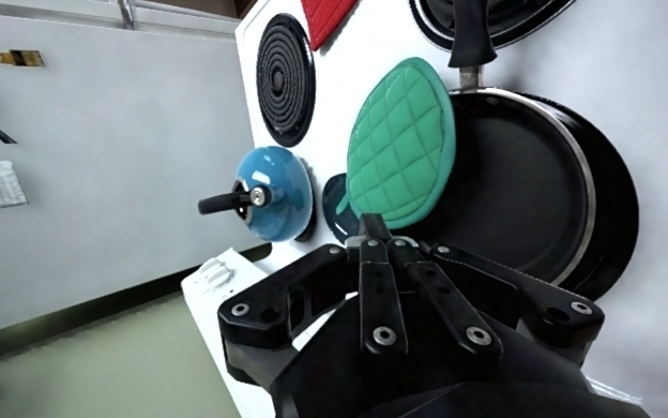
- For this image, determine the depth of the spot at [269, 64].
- approx. 56.0 centimeters
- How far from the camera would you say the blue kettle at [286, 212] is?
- approx. 49.1 centimeters
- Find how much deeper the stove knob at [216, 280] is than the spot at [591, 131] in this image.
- approx. 35.6 centimeters
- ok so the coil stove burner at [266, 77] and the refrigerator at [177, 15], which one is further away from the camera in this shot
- the refrigerator
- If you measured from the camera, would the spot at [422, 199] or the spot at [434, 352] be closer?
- the spot at [434, 352]
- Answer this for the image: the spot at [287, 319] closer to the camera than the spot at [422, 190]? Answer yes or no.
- yes
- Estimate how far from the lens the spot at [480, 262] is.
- approx. 11.4 centimeters
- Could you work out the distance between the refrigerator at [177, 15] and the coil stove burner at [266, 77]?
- approx. 44.4 centimeters
